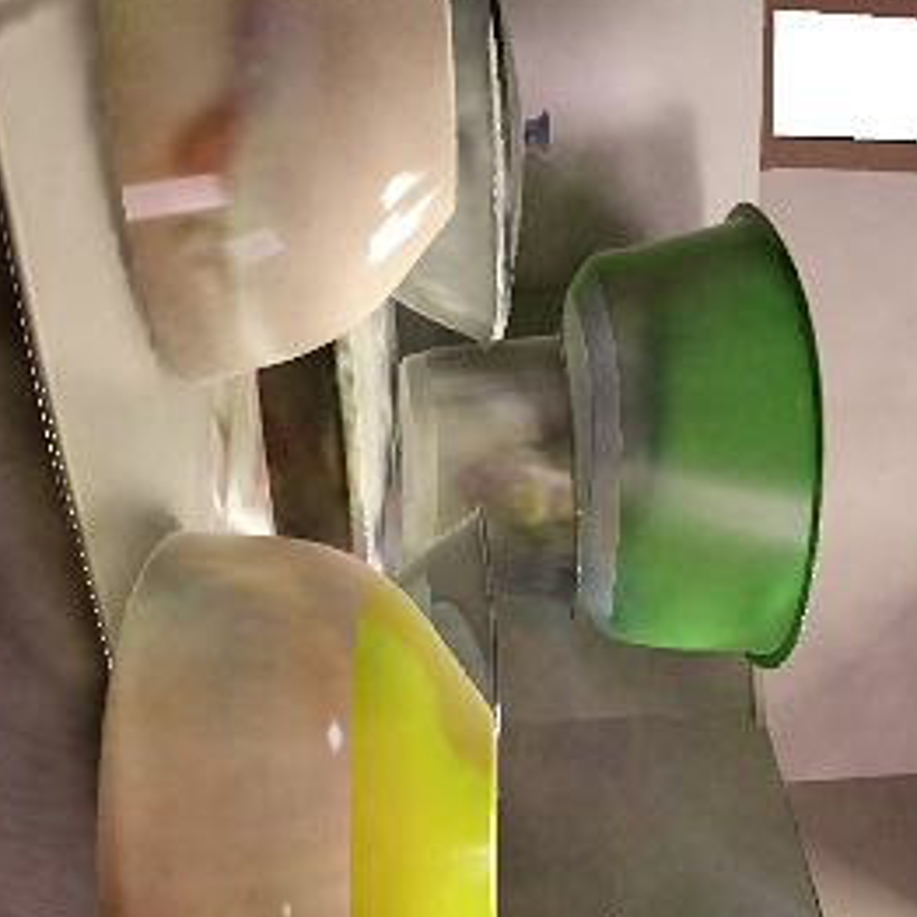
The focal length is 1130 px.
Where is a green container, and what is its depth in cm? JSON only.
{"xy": [740, 453], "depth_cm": 66.9}
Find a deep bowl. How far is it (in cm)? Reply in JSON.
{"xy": [355, 897], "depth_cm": 19.3}
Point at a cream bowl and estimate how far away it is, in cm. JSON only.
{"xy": [295, 54], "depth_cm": 20.2}
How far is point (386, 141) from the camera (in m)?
0.22
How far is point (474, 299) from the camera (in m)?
0.57
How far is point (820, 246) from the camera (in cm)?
167.8
